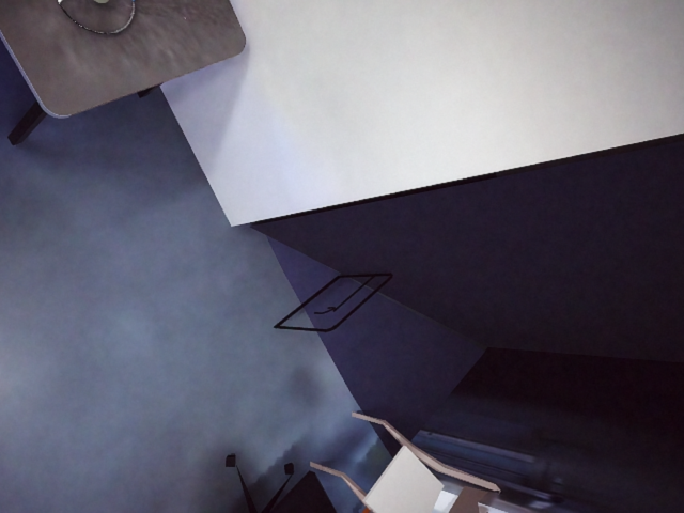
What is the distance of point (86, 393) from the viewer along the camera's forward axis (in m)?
2.247

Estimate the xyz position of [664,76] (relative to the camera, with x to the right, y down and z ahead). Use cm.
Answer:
(69.6, -39.0, 121.2)

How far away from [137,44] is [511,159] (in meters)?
1.205

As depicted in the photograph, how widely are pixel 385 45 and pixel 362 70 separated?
12.3 cm

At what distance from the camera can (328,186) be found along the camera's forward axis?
83.09 inches

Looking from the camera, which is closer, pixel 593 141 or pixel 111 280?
pixel 593 141

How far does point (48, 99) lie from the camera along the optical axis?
1529mm

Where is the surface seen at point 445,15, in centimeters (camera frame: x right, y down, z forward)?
(27.3, -64.0, 146.2)

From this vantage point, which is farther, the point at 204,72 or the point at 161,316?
the point at 161,316

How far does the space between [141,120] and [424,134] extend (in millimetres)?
1431

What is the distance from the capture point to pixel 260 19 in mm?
1907

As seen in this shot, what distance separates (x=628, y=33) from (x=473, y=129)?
45.6cm

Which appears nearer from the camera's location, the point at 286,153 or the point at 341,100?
the point at 341,100

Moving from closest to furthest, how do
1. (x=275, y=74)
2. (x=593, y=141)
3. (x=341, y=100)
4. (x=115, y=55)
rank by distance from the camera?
(x=593, y=141) < (x=115, y=55) < (x=341, y=100) < (x=275, y=74)

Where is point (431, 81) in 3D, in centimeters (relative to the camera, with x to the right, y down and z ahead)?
(25.7, -50.5, 158.9)

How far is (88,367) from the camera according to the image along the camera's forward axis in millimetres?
2259

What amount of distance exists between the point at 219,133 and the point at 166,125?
32.6cm

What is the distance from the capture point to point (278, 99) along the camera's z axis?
2.052 m

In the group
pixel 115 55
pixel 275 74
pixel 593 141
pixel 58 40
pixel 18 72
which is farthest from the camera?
pixel 18 72

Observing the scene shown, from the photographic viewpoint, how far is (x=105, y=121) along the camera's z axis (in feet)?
7.762

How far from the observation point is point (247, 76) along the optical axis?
2.101 meters

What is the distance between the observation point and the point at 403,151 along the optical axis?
178.4 centimetres

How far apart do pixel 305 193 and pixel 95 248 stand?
0.937 meters
